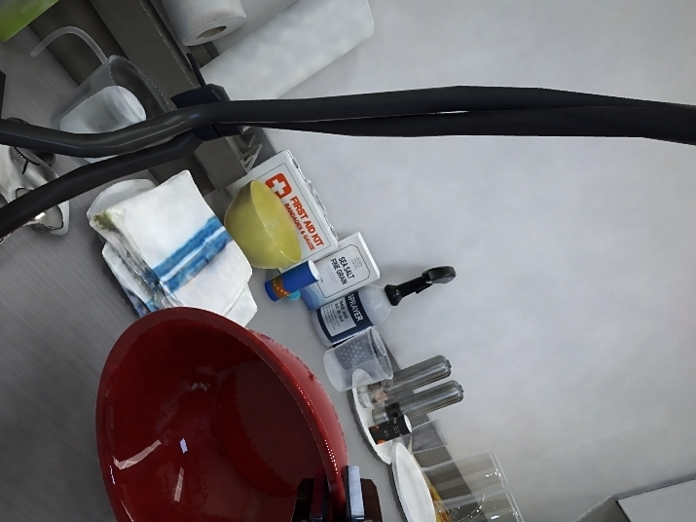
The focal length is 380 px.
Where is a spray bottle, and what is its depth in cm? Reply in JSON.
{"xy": [338, 318], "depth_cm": 79.8}
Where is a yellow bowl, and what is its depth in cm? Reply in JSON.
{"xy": [273, 248], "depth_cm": 58.7}
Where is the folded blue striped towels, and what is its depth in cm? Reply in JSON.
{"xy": [163, 240], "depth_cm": 38.4}
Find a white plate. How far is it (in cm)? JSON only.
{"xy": [418, 502], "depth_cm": 96.6}
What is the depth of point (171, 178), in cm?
42.3
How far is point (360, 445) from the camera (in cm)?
78.1
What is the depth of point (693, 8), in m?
0.643
